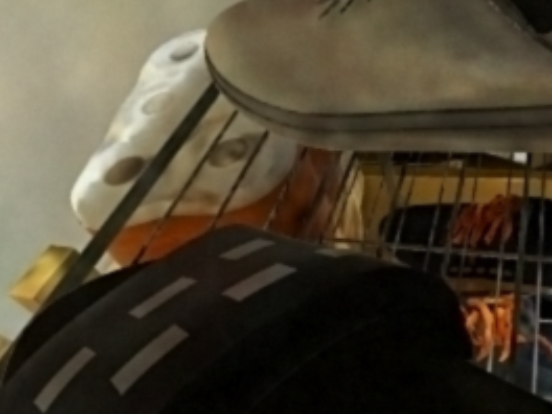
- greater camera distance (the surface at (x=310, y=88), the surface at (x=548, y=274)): The surface at (x=548, y=274)
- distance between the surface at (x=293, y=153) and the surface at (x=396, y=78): 0.289 m
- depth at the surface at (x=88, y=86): 0.860 m
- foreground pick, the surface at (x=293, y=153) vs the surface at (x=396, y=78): The surface at (x=396, y=78)
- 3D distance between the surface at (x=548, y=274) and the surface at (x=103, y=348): 0.495 m
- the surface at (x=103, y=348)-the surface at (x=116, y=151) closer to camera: The surface at (x=103, y=348)
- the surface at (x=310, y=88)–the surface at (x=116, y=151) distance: 0.364 m
